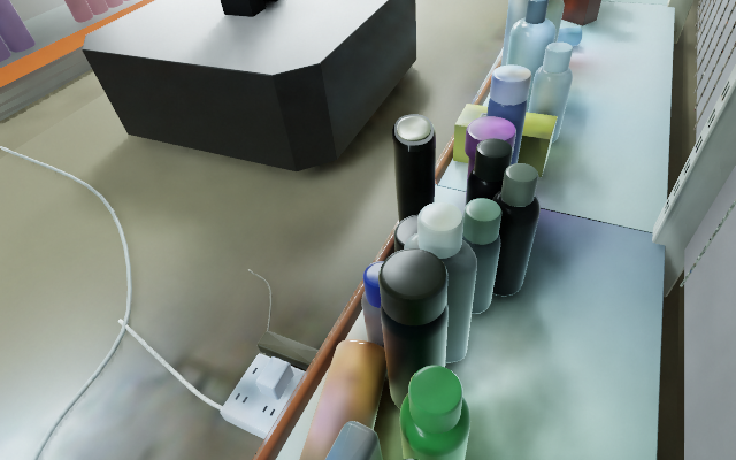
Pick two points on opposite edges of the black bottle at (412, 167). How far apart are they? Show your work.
Actual size ≈ 4.8 cm
Edge pixels: (394, 169), (435, 166)
Size in pixels = √((435 − 394)² + (169 − 166)²) = 41 px
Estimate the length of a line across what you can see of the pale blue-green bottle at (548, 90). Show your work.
Actual size ≈ 5.9 cm
Edge pixels: (532, 86), (568, 95)
Size in pixels = √((568 − 532)² + (95 − 86)²) = 37 px
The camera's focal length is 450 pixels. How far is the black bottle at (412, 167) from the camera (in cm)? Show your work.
Depth = focal length × actual size / size in pixels = 450 × 4.8 / 41 = 52.7 cm
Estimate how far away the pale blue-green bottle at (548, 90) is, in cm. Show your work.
Depth = focal length × actual size / size in pixels = 450 × 5.9 / 37 = 71.8 cm
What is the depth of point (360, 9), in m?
0.959
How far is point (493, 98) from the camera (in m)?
0.625
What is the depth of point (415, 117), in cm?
52.9
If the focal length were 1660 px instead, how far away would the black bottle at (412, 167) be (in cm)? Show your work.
Depth = focal length × actual size / size in pixels = 1660 × 4.8 / 41 = 194.3 cm
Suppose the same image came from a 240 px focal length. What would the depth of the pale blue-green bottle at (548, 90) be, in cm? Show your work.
Depth = focal length × actual size / size in pixels = 240 × 5.9 / 37 = 38.3 cm
